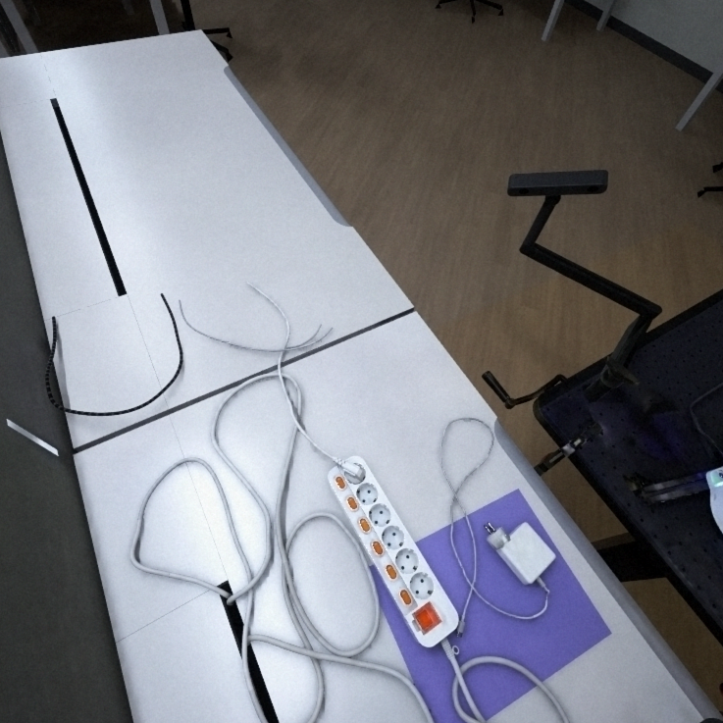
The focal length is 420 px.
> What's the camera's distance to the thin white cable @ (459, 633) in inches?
26.5 inches.
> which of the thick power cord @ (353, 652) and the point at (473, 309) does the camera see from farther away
The point at (473, 309).
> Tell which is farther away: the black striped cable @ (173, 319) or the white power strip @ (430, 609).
The black striped cable.
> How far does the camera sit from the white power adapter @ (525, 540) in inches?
28.7 inches.
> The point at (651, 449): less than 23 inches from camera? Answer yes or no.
No.
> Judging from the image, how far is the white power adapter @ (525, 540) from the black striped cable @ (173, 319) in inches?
33.4 inches.
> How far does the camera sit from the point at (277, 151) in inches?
51.9 inches.
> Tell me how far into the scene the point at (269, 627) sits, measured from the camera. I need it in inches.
26.2 inches.
